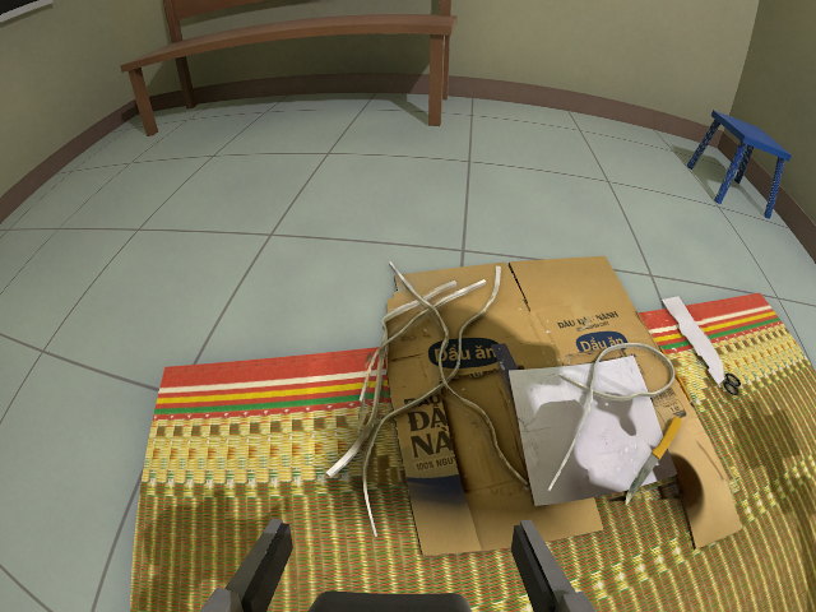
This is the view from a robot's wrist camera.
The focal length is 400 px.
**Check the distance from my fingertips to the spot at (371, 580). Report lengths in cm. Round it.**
45

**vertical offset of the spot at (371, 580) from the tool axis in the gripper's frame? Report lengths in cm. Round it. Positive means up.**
-31

